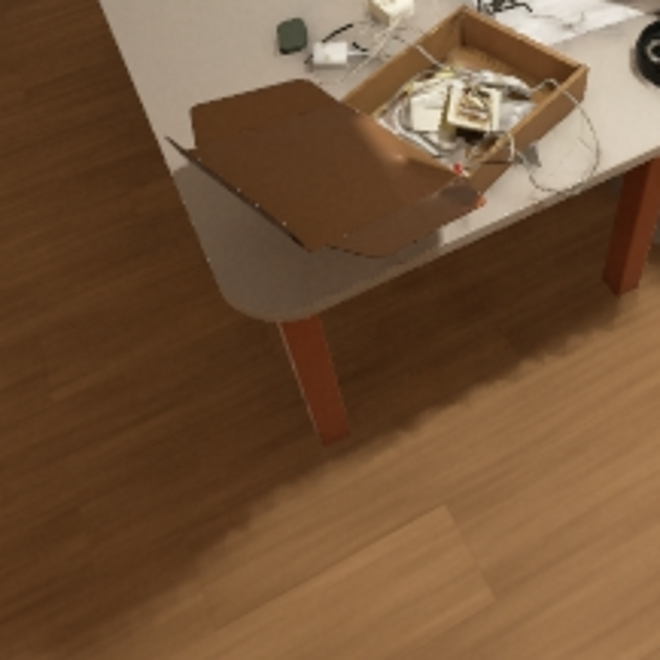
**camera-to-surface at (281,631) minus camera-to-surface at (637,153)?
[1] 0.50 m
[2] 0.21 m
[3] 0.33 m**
[1] 0.50 m

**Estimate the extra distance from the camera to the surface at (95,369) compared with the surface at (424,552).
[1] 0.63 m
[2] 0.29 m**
[2] 0.29 m

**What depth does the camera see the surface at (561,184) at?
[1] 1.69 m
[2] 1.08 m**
[2] 1.08 m

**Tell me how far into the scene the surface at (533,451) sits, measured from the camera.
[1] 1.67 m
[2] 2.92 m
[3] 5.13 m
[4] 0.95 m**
[1] 1.67 m

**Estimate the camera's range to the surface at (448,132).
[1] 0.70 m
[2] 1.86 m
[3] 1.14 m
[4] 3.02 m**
[3] 1.14 m

